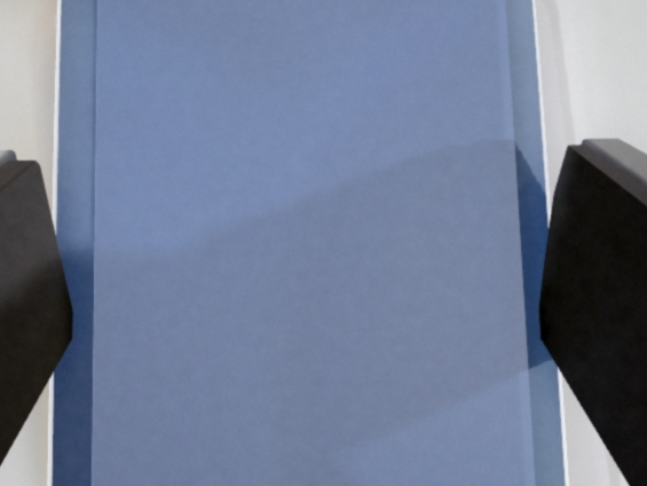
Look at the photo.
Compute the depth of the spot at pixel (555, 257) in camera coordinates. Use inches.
2.8 in

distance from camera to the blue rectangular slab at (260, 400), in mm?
74 mm

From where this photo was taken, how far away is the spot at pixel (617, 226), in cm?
5.7 cm

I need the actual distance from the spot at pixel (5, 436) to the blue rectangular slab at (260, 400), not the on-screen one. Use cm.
2.8 cm

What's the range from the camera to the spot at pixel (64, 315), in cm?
7.3 cm

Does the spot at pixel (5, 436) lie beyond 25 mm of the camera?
yes

